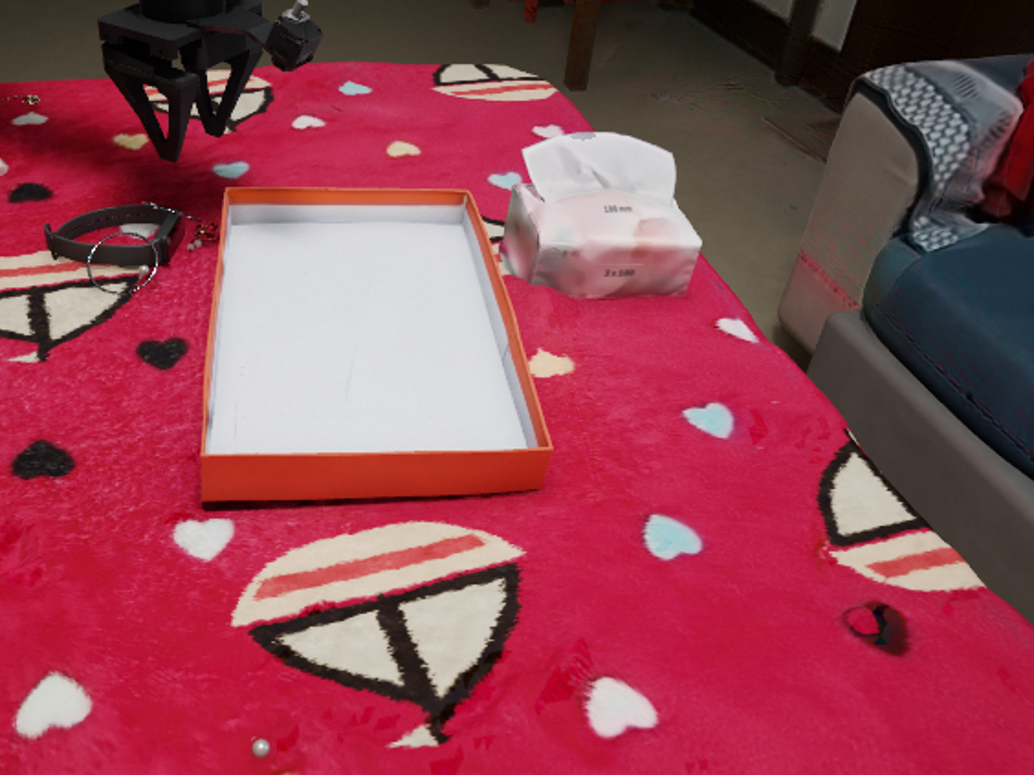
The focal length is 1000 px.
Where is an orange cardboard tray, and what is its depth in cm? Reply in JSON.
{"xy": [305, 387], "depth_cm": 61.8}
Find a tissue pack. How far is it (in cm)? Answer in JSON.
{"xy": [604, 242], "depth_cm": 69.0}
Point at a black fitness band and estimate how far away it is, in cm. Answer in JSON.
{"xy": [176, 228], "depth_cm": 73.5}
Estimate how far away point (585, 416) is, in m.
0.613
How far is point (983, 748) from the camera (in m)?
0.439
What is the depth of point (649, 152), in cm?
74.1
